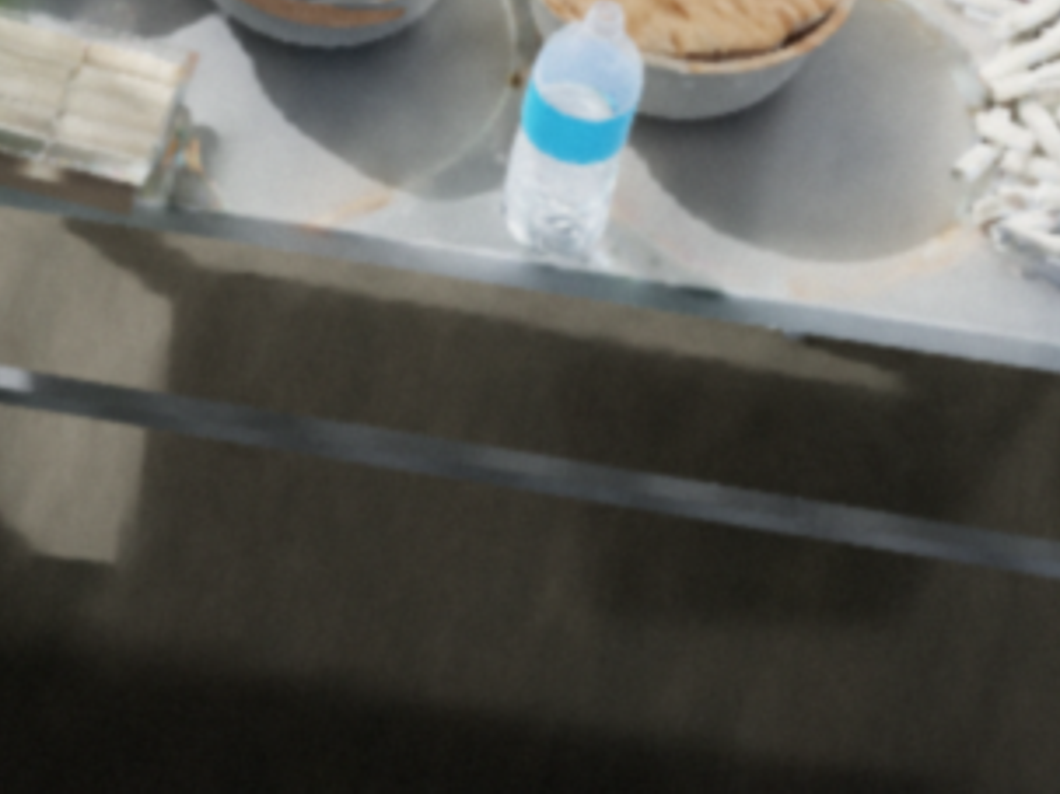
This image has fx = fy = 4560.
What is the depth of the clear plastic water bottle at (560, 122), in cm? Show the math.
Physical size ≈ 8.8 cm
Edge pixels: (521, 112), (625, 140)
Size in pixels = √((625 - 521)² + (140 - 112)²) = 108 px
Distance = focal length × physical size / size in pixels = 4560 × 8.8 / 108 = 371.6 cm
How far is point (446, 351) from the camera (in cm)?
455.7
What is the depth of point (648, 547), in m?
4.42
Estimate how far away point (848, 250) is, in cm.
386.9
